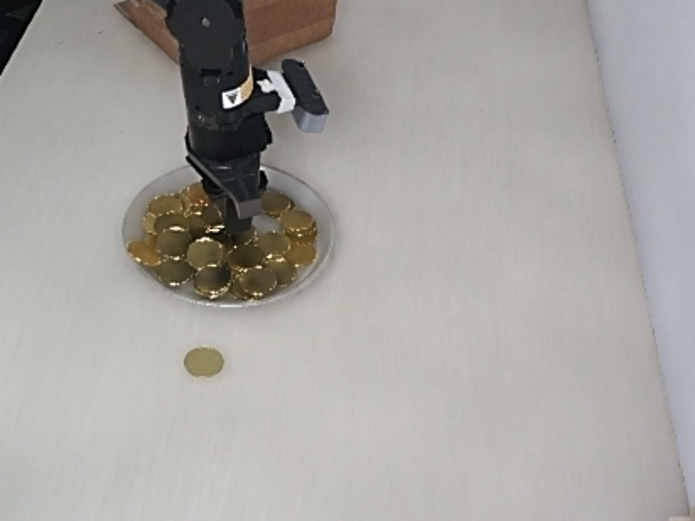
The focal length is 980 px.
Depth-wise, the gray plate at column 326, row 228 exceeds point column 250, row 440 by 17 cm.
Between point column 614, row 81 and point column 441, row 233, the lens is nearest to point column 441, row 233.
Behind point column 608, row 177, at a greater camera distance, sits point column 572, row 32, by 21 cm.
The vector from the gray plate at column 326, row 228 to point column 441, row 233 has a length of 12 cm.
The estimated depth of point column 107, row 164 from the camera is 102 cm.
